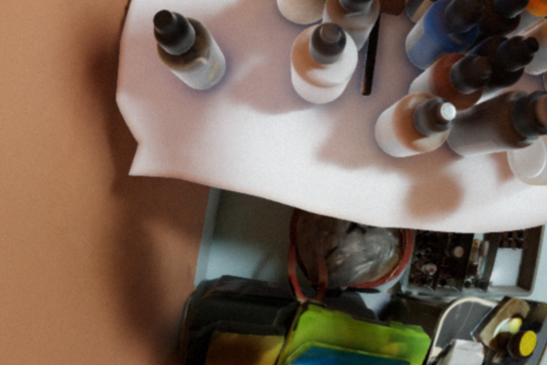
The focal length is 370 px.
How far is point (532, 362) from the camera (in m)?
0.696
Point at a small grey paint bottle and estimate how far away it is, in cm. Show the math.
Location: (193, 61)
Endpoints: (174, 73), (214, 40)
Size in pixels = √((214 - 174)² + (73 - 40)²) = 52 px
Physical size ≈ 3.1 cm
Depth = focal length × physical size / size in pixels = 370 × 3.1 / 52 = 22.1 cm
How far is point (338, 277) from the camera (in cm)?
82.1
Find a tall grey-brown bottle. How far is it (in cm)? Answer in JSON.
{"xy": [474, 134], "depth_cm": 21.4}
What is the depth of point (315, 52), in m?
0.188
